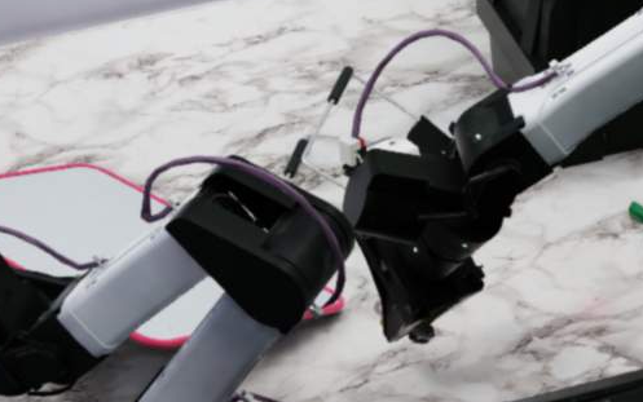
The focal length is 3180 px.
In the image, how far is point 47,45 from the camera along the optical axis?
3328mm

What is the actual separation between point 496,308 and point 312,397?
0.211m

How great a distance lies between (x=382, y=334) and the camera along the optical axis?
2946mm

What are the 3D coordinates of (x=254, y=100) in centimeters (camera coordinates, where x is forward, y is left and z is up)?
(324.4, 6.9, 10.3)

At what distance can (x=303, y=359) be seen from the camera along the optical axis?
2918 mm

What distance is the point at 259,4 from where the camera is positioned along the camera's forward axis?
3.383 metres

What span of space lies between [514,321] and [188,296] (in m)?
0.310

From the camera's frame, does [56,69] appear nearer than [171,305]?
No

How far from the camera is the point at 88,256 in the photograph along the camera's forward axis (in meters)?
2.916

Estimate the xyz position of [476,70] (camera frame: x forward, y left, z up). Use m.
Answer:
(3.280, -0.160, 0.135)

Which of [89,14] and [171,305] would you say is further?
[89,14]

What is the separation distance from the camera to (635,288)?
9.815ft

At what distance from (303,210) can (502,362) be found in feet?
1.611

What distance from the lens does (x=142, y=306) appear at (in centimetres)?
254.3

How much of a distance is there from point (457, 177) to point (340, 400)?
0.296m

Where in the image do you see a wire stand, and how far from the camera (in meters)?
[290, 172], 3.132 meters

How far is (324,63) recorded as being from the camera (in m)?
3.293

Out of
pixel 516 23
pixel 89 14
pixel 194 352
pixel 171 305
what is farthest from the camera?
pixel 89 14
